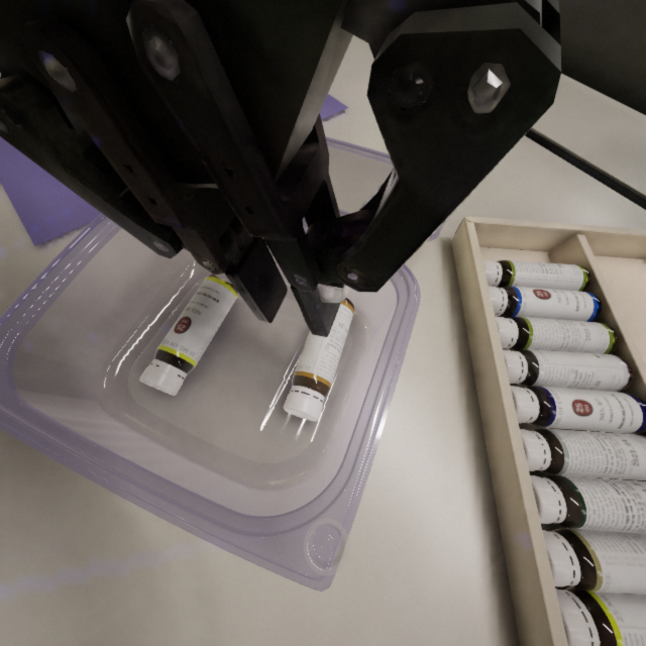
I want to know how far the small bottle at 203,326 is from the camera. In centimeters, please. Roughly 17.4 cm
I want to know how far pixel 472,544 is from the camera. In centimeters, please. Roughly 15.1 cm
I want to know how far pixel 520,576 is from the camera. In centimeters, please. Roughly 13.6 cm
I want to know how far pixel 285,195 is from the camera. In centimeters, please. Roughly 7.0 cm
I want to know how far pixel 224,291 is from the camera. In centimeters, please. Roughly 18.6 cm
